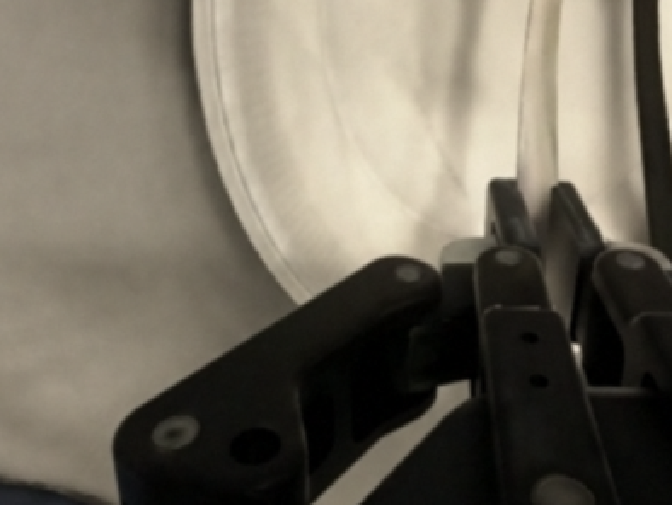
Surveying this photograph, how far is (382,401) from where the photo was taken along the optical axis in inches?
5.02

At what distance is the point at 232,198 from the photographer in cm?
15.0

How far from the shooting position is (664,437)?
89mm

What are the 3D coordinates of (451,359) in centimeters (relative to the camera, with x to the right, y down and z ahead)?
(2.0, 1.8, 12.5)

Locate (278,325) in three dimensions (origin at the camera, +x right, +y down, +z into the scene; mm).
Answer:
(-8, 10, 109)

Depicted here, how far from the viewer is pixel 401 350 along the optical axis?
0.403ft

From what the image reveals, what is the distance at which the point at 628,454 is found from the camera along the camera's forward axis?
8.7 centimetres

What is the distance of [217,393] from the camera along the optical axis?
9.6 cm

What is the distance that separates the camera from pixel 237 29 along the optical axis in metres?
0.134

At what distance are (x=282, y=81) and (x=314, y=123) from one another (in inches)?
0.72

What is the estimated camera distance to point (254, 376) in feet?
0.324

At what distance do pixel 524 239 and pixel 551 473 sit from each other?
66 millimetres

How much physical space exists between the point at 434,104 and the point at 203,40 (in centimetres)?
7.7

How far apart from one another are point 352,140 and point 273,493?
114 mm

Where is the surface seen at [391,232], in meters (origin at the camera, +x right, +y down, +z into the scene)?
(0.015, -0.006, 0.194)

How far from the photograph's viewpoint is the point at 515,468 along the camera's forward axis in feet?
0.254

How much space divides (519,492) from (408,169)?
5.13 inches

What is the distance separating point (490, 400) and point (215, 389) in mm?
35
